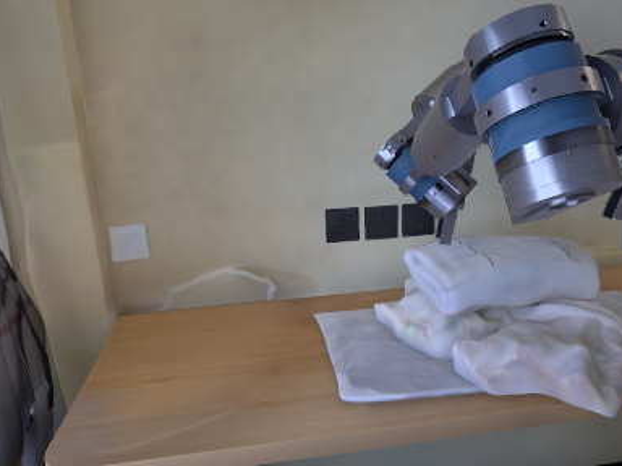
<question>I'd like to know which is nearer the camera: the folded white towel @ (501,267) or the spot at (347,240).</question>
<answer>the folded white towel @ (501,267)</answer>
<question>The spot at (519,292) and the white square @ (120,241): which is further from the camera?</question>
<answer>the white square @ (120,241)</answer>
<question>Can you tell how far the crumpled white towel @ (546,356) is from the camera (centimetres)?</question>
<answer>84 cm</answer>
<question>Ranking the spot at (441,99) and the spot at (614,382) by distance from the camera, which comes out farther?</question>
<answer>the spot at (614,382)</answer>
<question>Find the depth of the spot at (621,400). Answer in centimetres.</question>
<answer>76 cm</answer>
